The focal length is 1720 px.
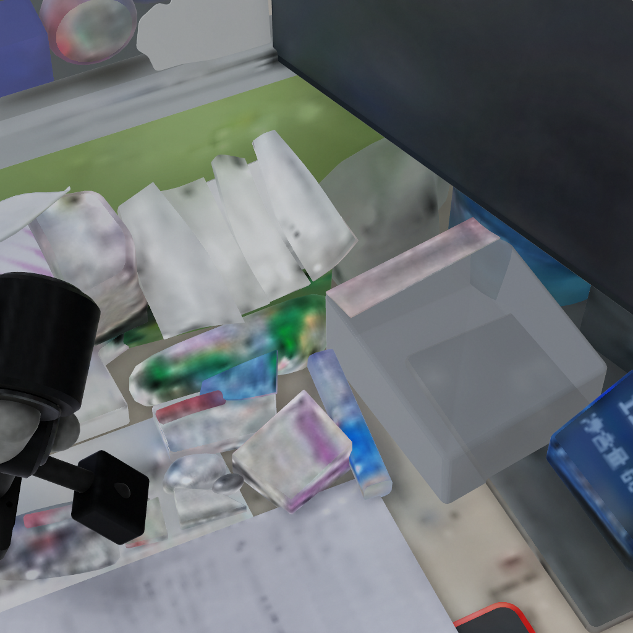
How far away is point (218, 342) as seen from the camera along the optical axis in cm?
115.2

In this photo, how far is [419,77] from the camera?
1.020 m

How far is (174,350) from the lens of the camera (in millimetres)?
1152

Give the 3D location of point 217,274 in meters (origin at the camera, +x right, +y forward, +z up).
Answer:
(-0.064, 1.114, 0.027)

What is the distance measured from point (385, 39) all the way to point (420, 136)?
6.8 cm

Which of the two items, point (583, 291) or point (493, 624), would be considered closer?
point (493, 624)

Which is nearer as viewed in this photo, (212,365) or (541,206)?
(541,206)

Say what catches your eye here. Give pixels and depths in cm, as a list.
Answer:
- translucent grey plastic box (509, 376): 110.2 cm

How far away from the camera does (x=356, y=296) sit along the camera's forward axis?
1.123 m

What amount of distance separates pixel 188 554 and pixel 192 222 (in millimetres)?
216

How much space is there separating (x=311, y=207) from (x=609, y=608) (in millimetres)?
319

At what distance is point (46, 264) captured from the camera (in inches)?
41.65

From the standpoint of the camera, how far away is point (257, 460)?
1091mm

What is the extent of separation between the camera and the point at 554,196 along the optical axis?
3.252ft

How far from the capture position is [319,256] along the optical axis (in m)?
1.127

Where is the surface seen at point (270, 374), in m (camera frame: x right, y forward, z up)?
(-0.030, 1.124, -0.038)

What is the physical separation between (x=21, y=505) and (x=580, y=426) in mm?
359

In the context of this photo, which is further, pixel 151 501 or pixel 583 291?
pixel 583 291
